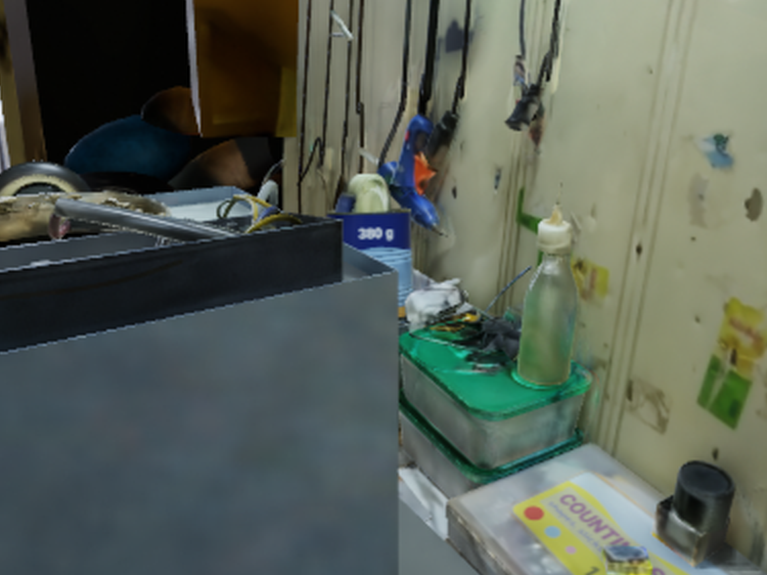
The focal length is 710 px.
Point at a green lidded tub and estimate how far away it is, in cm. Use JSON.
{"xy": [424, 432], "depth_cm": 74.5}
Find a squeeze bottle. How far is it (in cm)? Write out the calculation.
Position in the image: (553, 359)
Opposite edges: (542, 386), (556, 256)
Size in the image = sqrt((556 - 542)^2 + (386 - 256)^2) = 131 px
True size: about 13.3 cm
Depth = focal length * true size / size in the image = 710 * 13.3 / 131 = 72.1 cm
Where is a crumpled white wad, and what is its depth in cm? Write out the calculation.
Position in the image: (424, 307)
Opposite edges: (405, 309), (468, 293)
Size in the image = sqrt((468 - 405)^2 + (309 - 293)^2) = 65 px
True size: about 7.7 cm
Depth = focal length * true size / size in the image = 710 * 7.7 / 65 = 84.1 cm
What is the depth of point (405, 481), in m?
0.768
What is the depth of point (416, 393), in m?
0.767
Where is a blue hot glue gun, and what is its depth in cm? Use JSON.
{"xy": [408, 172], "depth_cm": 93.3}
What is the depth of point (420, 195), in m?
0.945
